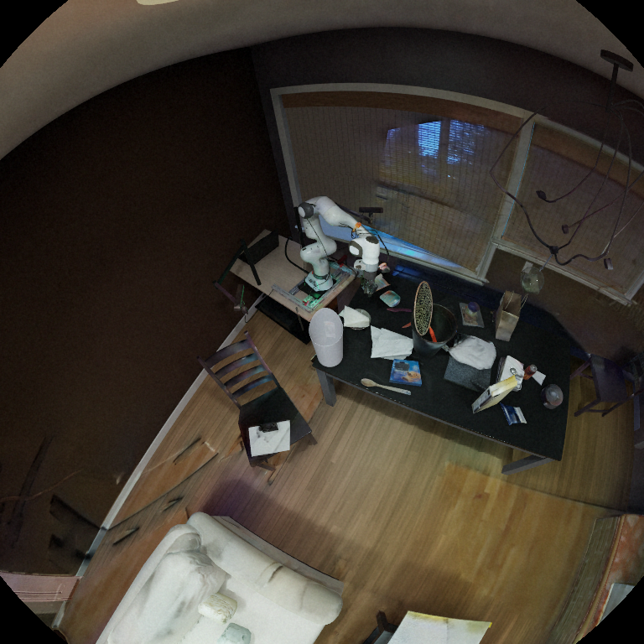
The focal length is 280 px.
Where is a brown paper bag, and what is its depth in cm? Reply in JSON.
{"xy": [506, 318], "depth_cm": 153.9}
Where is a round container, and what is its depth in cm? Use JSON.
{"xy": [553, 400], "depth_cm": 132.3}
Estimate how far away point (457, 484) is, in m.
1.814
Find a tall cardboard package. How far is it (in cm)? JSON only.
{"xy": [509, 383], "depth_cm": 121.8}
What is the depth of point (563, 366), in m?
1.493
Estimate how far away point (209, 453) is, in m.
2.195
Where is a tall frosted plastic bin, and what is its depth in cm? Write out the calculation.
Location: (321, 335)
Endpoints: (325, 307), (325, 366)
Size in the image = 366 - 307 = 59 px
True size ≈ 36.5 cm
Depth = focal length × true size / size in the image = 280 × 36.5 / 59 = 173.2 cm
